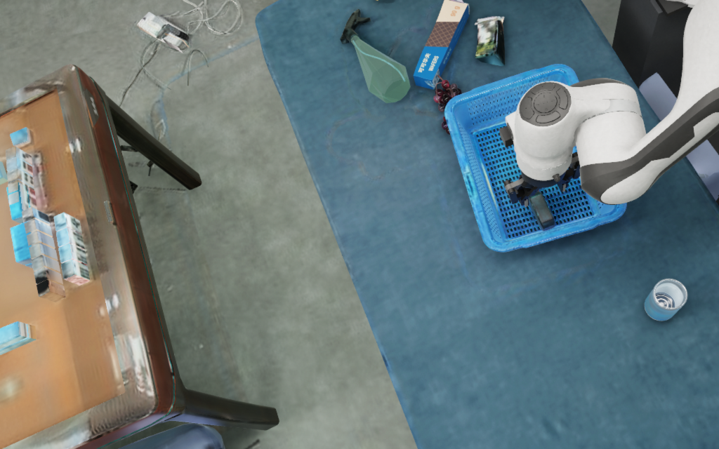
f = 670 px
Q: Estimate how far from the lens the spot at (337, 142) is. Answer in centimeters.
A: The depth is 151 cm.
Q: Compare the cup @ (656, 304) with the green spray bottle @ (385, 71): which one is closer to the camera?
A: Looks like the cup.
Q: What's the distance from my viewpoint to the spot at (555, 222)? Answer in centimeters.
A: The depth is 133 cm.
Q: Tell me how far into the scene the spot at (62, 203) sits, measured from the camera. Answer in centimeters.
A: Approximately 163 cm.
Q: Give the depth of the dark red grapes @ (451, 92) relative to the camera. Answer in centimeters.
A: Estimated at 144 cm.
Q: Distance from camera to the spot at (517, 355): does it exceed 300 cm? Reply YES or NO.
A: NO
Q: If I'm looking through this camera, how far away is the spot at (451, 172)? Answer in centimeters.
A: It's roughly 142 cm from the lens.
